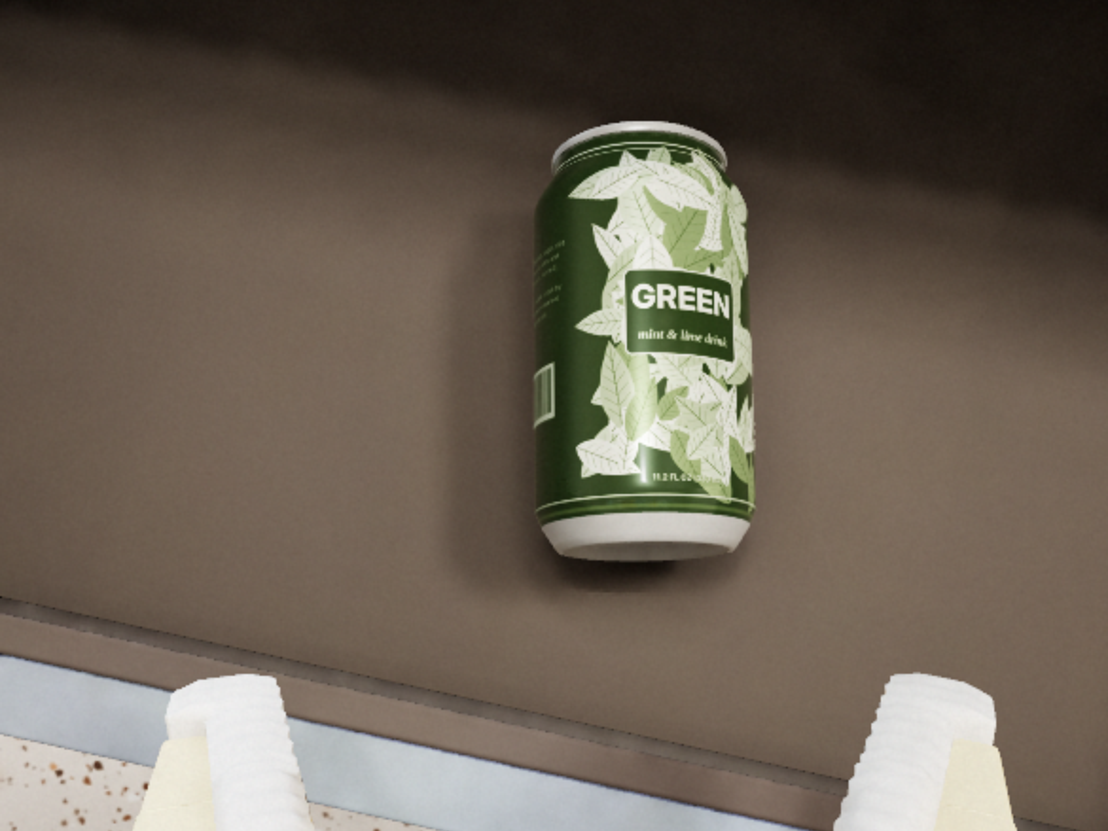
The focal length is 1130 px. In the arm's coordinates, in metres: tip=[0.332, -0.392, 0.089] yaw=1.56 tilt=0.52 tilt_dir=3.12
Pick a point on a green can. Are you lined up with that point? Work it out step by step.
Green can: pixel (654, 233)
Spot straight below the gripper: (590, 688)
Gap right in the picture: about 0.018 m
Gap up in the picture: about 0.126 m
Picture right, in the arm's axes = (cos(yaw), sin(yaw)) = (cos(1.56), sin(1.56)) = (0.011, 1.000)
Picture up, in the arm's axes = (-sin(yaw), cos(yaw)) = (-1.000, 0.011)
Move = gap right * picture right + gap up * picture up = 0.018 * (0.011, 1.000) + 0.126 * (-1.000, 0.011) = (-0.126, 0.019) m
New position = tip + move = (0.332, -0.392) + (-0.126, 0.019) = (0.206, -0.373) m
Distance to move = sqrt((-0.126)^2 + 0.019^2) = 0.127 m
Lined up (within 0.02 m)? 0.127 >= 0.02, so no
